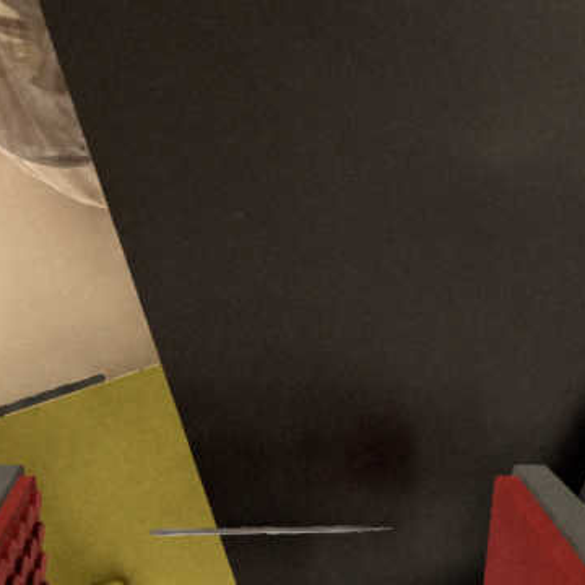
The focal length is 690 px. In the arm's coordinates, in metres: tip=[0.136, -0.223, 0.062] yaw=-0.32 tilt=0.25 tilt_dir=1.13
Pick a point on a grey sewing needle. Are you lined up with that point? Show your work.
Grey sewing needle: pixel (249, 530)
Where the gripper would land: (259, 480)
Gap right in the image ≈ -0.001 m
Gap up in the image ≈ -0.009 m
Image right, in the arm's axes = (cos(yaw), sin(yaw)) = (cos(-0.32), sin(-0.32)) = (0.949, -0.315)
Image up, in the arm's axes = (-sin(yaw), cos(yaw)) = (0.315, 0.949)
Move = gap right × image right + gap up × image up = -0.001 × (0.949, -0.315) + (-0.009) × (0.315, 0.949) = (-0.004, -0.008) m
Goal = tip + move = (0.136, -0.223) + (-0.004, -0.008) = (0.132, -0.231) m
Length of the move = √((-0.004)² + (-0.008)²) = 0.009 m
Lined up (within 0.02 m)? 0.009 < 0.02, so yes
